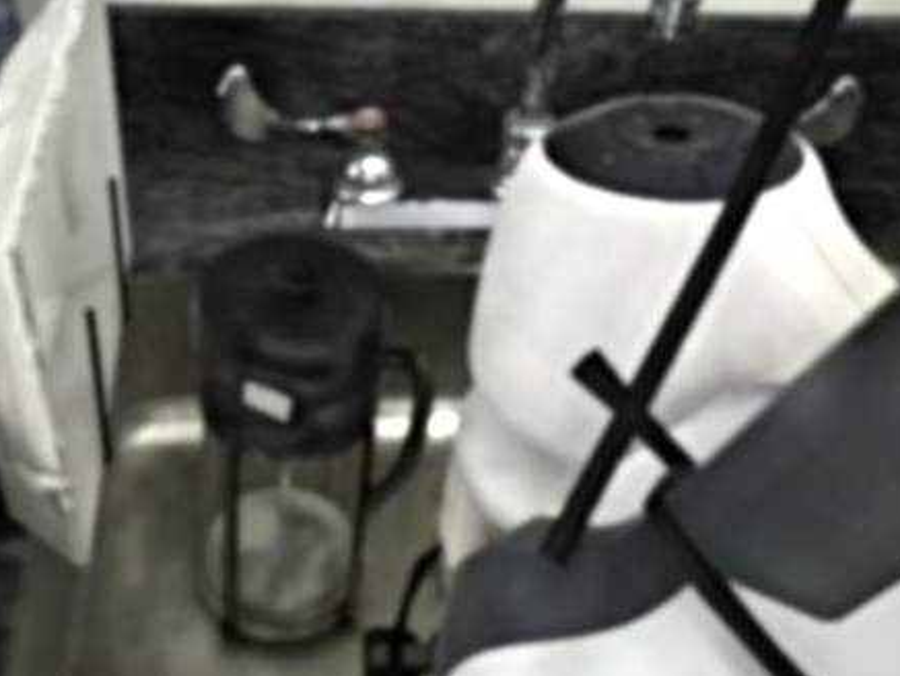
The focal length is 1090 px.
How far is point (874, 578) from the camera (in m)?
0.155
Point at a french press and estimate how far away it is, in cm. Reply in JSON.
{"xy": [283, 501], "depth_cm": 53.5}
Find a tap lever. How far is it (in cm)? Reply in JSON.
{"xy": [237, 89], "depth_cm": 62.5}
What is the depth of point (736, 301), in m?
0.271
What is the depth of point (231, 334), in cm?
48.3
